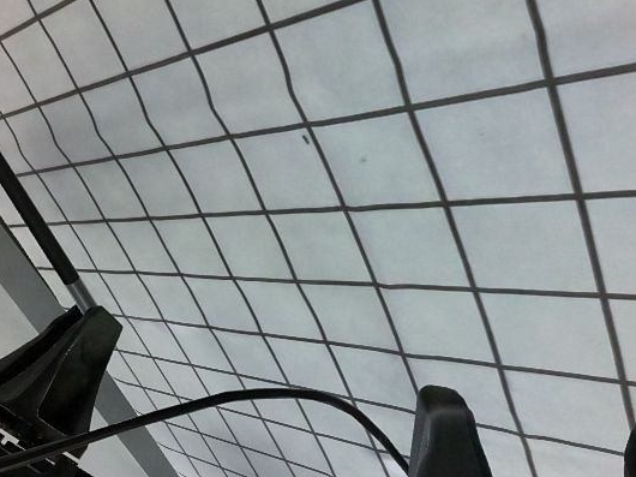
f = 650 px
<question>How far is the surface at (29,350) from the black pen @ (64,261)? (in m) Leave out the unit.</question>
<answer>0.051</answer>
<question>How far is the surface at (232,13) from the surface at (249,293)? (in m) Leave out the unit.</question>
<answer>0.154</answer>
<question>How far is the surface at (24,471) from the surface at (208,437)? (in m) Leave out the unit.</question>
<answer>0.230</answer>
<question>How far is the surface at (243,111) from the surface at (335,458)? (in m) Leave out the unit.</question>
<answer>0.233</answer>
